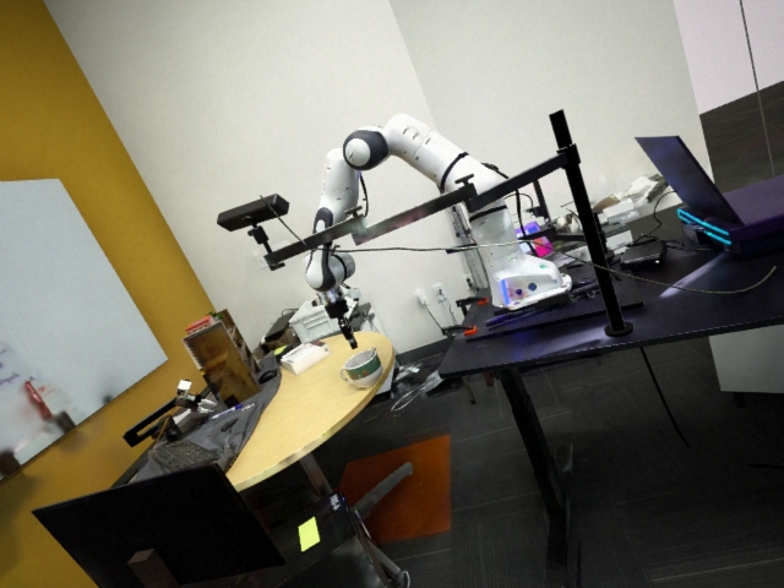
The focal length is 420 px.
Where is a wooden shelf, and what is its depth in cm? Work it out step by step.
Position in the image: (223, 377)
Opposite edges: (205, 327), (246, 400)
Size in the image = sqrt((246 - 205)**2 + (400 - 327)**2) = 84 px
Real size ~ 35.0 cm
Distance from the camera = focal length * real size / size in the image = 420 * 35.0 / 84 = 175.0 cm
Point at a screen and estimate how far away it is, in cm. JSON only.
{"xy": [168, 523], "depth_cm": 98.8}
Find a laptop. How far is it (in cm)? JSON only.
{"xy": [704, 201], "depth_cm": 108.7}
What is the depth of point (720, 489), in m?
1.371
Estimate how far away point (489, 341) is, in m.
1.160
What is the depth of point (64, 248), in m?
2.317
